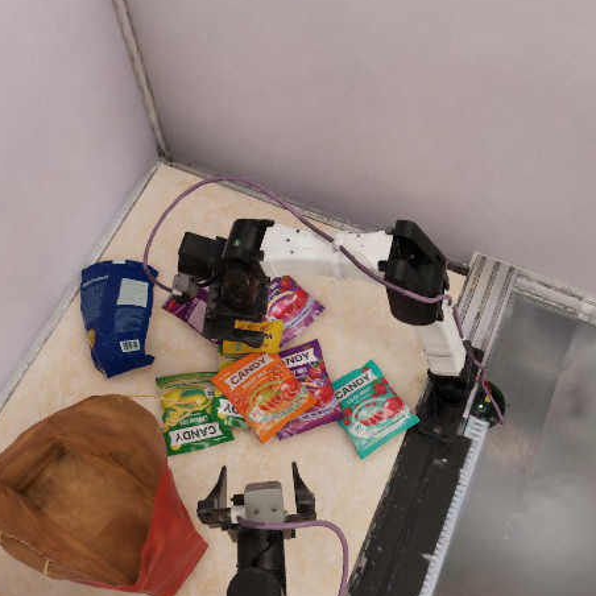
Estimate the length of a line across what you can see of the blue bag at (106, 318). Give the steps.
True span ≈ 13.6 cm
Edge pixels: (83, 319), (150, 318)
Span in the image = √((150 − 83)² + (319 − 318)²) = 67 px
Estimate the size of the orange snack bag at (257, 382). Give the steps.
True span ≈ 15.0 cm
Edge pixels: (239, 359), (288, 421)
Span in the image = √((288 − 239)² + (421 − 359)²) = 79 px
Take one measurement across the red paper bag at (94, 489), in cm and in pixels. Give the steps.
True span ≈ 27.5 cm
Edge pixels: (74, 582), (115, 394)
Span in the image = √((115 − 74)² + (582 − 394)²) = 192 px
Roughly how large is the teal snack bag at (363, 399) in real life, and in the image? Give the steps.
True span ≈ 15.1 cm
Edge pixels: (346, 374), (390, 439)
Span in the image = √((390 − 346)² + (439 − 374)²) = 78 px
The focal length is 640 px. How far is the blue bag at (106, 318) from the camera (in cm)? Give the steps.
Distance = focal length × true span ÷ span in the image = 640 × 13.6 ÷ 67 = 129.9 cm
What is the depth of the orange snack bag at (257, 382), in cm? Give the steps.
Distance = focal length × true span ÷ span in the image = 640 × 15.0 ÷ 79 = 121.5 cm
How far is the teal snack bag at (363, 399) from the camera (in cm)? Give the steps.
Distance = focal length × true span ÷ span in the image = 640 × 15.1 ÷ 78 = 123.9 cm
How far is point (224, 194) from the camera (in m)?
1.393
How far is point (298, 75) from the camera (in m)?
1.117
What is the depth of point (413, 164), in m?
1.188
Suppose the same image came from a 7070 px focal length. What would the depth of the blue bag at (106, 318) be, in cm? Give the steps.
Distance = focal length × true span ÷ span in the image = 7070 × 13.6 ÷ 67 = 1435.1 cm
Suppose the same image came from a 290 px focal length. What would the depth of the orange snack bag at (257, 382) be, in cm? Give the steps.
Distance = focal length × true span ÷ span in the image = 290 × 15.0 ÷ 79 = 55.1 cm
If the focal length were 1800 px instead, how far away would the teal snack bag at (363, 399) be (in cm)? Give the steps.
Distance = focal length × true span ÷ span in the image = 1800 × 15.1 ÷ 78 = 348.5 cm
